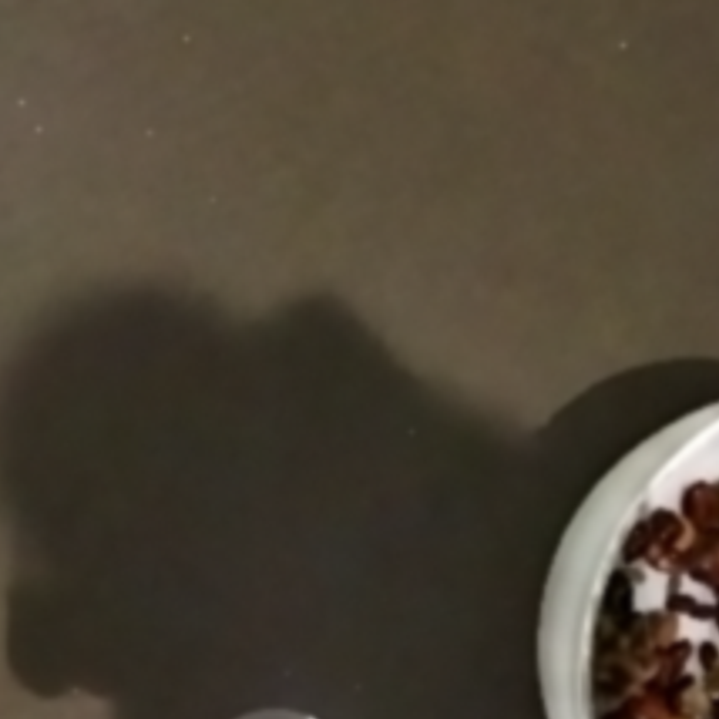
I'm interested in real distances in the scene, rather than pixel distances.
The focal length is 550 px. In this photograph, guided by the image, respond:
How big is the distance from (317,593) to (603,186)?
192 millimetres

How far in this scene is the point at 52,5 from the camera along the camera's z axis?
0.24 m

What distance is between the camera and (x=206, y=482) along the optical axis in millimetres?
197

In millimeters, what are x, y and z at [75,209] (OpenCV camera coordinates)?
(-111, -49, 218)

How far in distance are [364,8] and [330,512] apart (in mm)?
196

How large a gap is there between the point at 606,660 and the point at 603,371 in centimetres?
10.6

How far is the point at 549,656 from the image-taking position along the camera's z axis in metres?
0.14

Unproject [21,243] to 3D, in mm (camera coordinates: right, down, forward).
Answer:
(-130, -37, 213)

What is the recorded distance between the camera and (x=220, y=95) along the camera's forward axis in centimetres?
23.6

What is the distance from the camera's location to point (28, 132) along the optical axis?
8.81 inches

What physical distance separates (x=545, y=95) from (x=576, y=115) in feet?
0.05

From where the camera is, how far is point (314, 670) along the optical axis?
0.18 meters

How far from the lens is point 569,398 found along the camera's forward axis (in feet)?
0.72

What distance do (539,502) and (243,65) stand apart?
0.665 ft

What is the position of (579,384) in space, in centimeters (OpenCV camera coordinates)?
(8.2, 1.8, 22.2)

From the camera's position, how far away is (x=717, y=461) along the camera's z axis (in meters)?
0.20

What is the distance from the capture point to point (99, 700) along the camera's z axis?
0.17 meters
